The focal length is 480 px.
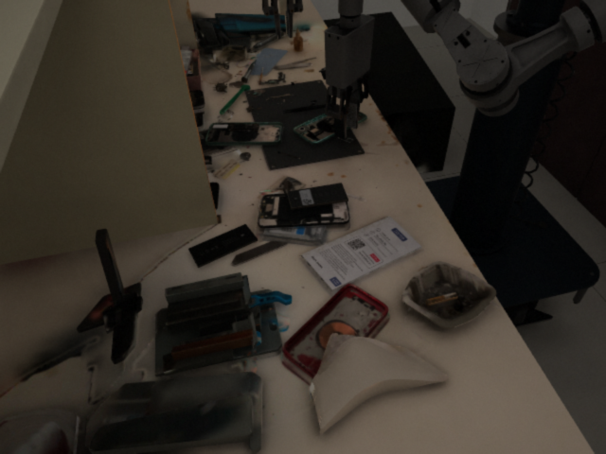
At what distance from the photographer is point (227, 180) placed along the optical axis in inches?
34.79

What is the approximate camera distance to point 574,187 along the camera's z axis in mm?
1891

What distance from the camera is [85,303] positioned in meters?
0.689

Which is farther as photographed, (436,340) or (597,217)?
(597,217)

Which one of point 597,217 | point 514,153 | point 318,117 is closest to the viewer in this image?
point 318,117

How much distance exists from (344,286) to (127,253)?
34.9 cm

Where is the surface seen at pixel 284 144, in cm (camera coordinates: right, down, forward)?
(-3.7, -16.6, 95.6)

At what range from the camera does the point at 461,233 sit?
4.456ft

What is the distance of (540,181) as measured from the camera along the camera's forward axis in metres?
1.984

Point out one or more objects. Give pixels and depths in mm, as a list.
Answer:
- white crumpled sheet [336,388]: 548 mm
- ashtray [475,294]: 662 mm
- dark grey work mat [276,112]: 1047 mm
- dark grey case [153,403]: 564 mm
- white printed packet [384,240]: 750 mm
- clamp fixture [242,323]: 602 mm

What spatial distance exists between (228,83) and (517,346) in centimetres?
86.8

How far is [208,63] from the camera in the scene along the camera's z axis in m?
1.239

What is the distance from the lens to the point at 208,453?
0.530m

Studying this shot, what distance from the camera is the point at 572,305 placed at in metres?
1.530

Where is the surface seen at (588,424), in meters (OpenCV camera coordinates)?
(0.752, 0.520, 1.259)

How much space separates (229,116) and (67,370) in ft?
2.045

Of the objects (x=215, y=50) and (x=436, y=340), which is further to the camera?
(x=215, y=50)

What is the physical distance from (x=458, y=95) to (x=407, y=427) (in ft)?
7.515
